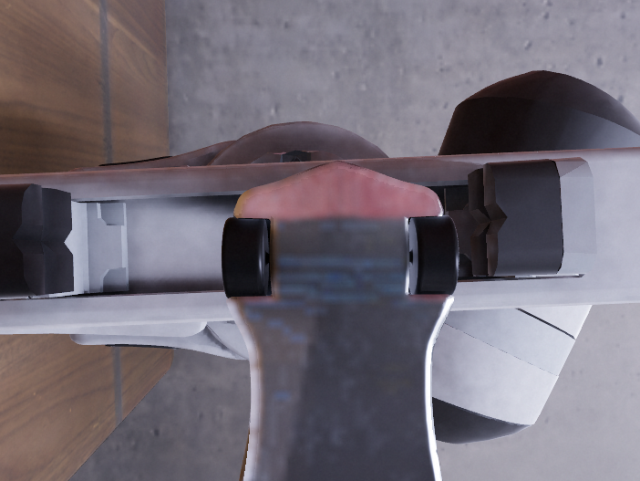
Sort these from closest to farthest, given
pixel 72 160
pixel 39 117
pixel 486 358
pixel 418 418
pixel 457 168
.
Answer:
pixel 418 418, pixel 457 168, pixel 486 358, pixel 39 117, pixel 72 160

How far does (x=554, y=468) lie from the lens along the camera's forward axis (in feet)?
2.73

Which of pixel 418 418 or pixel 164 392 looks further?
pixel 164 392

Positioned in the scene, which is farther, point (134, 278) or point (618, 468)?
point (618, 468)

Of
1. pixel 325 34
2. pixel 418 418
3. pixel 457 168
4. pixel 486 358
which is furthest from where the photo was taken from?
pixel 325 34

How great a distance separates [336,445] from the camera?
0.248 ft

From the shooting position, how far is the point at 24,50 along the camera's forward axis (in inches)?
16.20

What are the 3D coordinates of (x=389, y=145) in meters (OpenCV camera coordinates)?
(0.092, -0.125, 0.803)

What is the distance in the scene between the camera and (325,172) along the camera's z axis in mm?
80

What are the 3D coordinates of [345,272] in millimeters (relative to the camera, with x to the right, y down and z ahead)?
(3, 4, 78)

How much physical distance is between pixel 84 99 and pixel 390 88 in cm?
41.6

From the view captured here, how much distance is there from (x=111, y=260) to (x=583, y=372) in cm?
81.6

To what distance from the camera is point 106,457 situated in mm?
815

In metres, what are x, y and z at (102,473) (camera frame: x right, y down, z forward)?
(-0.294, 0.314, 0.816)

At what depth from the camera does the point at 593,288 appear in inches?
5.29

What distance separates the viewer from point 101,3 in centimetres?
55.7

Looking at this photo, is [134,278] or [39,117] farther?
[39,117]

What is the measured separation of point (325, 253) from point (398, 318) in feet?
0.04

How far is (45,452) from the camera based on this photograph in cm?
43.5

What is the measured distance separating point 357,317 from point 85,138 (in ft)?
1.62

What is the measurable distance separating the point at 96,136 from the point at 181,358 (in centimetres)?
36.9

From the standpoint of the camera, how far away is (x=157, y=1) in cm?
74.5

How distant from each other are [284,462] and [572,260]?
0.165 ft
